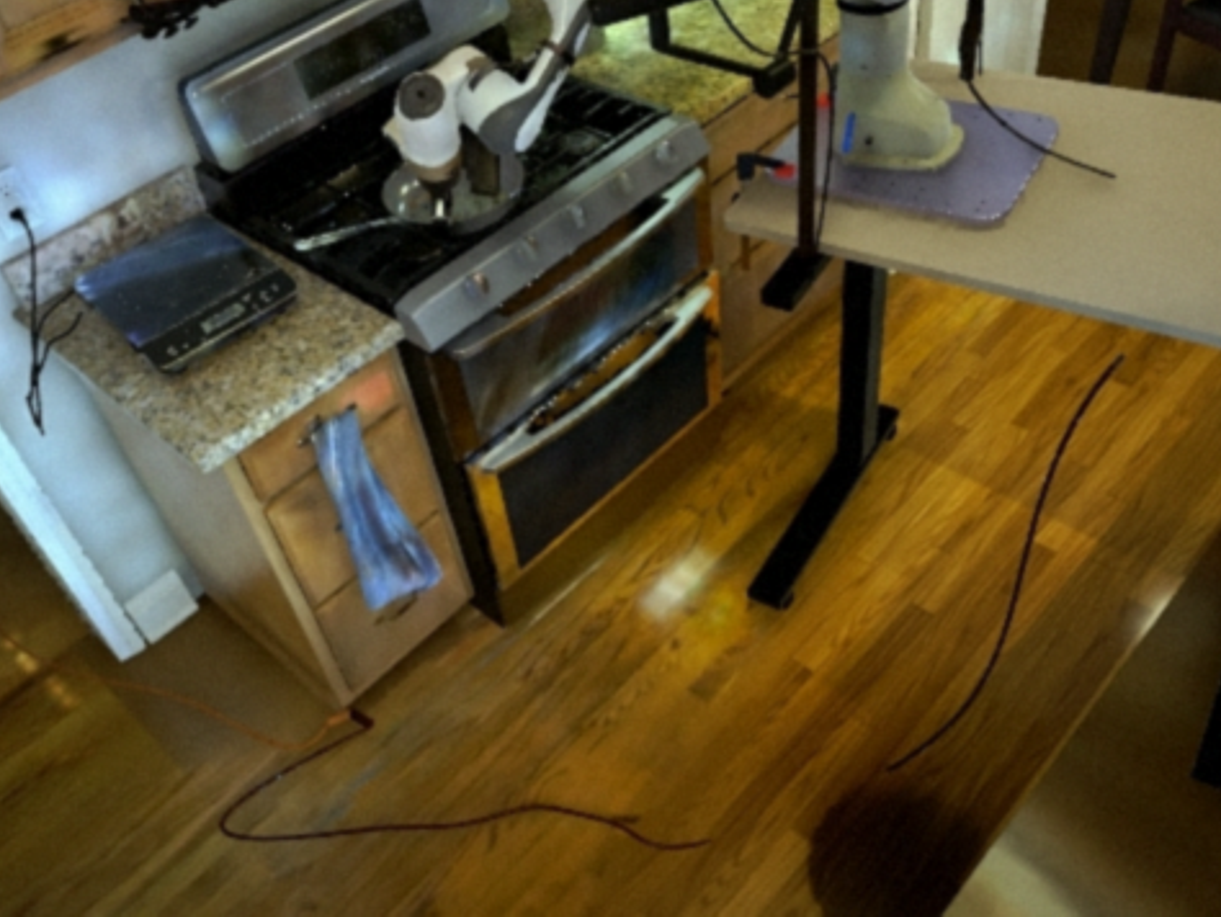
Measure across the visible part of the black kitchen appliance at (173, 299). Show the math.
Physical size ≈ 28.5 cm
Opposite edges: (116, 332), (257, 251)
Size in pixels = √((257 - 116)² + (332 - 251)²) = 163 px
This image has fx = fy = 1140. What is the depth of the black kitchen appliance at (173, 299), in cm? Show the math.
Depth = focal length · physical size / size in pixels = 1140 · 28.5 / 163 = 199.3 cm
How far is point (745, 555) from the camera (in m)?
2.66
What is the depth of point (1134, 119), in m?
1.96
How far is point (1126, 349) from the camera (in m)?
2.97
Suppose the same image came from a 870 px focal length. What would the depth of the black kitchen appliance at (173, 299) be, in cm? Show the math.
Depth = focal length · physical size / size in pixels = 870 · 28.5 / 163 = 152.1 cm
